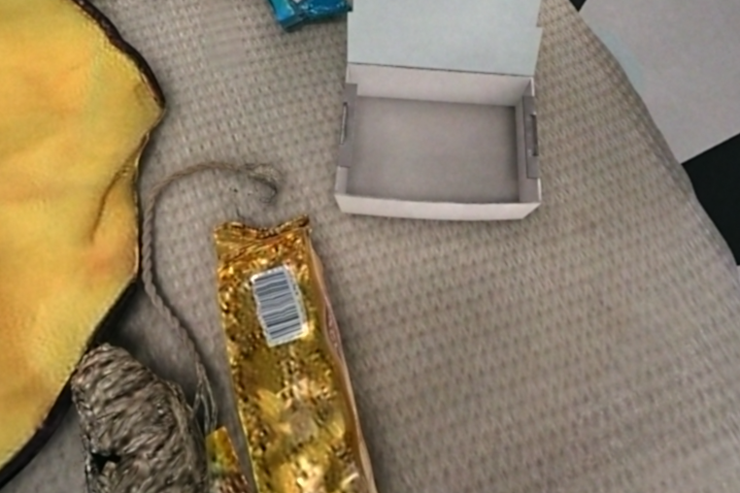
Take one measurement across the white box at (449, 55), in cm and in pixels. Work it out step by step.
Real span ≈ 12.8 cm
Endpoints: (347, 45), (535, 64)
Apparent span = sqrt((535 - 347)^2 + (64 - 45)^2) = 189 px
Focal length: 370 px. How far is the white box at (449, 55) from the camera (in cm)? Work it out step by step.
Depth = focal length * real span / apparent span = 370 * 12.8 / 189 = 25.1 cm
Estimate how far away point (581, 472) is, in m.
0.223
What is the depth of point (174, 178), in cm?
25.6
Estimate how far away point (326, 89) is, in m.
0.290
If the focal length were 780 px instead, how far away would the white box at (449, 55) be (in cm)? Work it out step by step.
Depth = focal length * real span / apparent span = 780 * 12.8 / 189 = 52.8 cm
